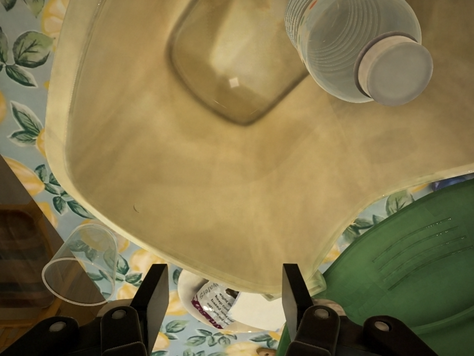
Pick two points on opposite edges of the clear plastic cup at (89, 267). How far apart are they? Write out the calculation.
Physical span ≈ 9.3 cm
Edge pixels: (61, 246), (114, 287)
Span in pixels = sqrt((114 - 61)^2 + (287 - 246)^2) = 67 px
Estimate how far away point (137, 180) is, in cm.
24.3
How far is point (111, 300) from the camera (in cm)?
59.9
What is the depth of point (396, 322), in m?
0.11
